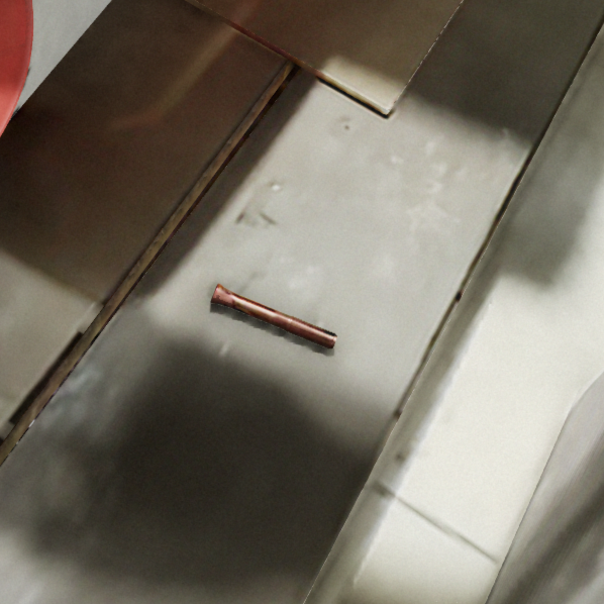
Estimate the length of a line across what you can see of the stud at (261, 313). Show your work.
Actual size ~ 5.5 cm
Edges: (213, 292), (334, 344)
Size in pixels = sqrt((334 - 213)**2 + (344 - 292)**2) = 132 px
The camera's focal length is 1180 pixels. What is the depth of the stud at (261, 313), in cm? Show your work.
Depth = focal length * actual size / size in pixels = 1180 * 5.5 / 132 = 49.2 cm
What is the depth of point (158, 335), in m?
0.485
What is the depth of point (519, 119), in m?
0.602
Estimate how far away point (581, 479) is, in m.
0.502
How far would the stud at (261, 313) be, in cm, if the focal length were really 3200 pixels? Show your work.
Depth = focal length * actual size / size in pixels = 3200 * 5.5 / 132 = 133.3 cm
